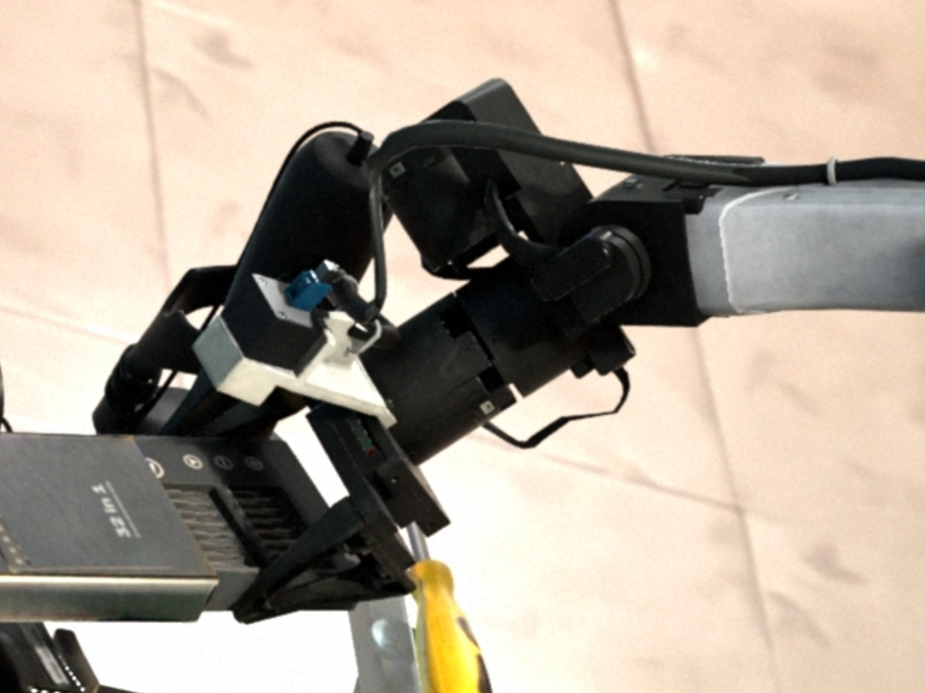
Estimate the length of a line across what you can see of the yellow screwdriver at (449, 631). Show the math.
True size ≈ 2.7 cm
Edge pixels: (415, 638), (471, 627)
Size in pixels = sqrt((471 - 415)^2 + (638 - 627)^2) = 57 px
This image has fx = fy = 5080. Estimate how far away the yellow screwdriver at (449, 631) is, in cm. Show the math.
Depth = focal length * true size / size in pixels = 5080 * 2.7 / 57 = 240.6 cm
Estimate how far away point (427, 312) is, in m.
2.237
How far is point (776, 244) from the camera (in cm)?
213.8
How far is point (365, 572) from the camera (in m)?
2.235
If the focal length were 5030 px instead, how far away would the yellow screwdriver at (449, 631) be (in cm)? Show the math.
Depth = focal length * true size / size in pixels = 5030 * 2.7 / 57 = 238.3 cm
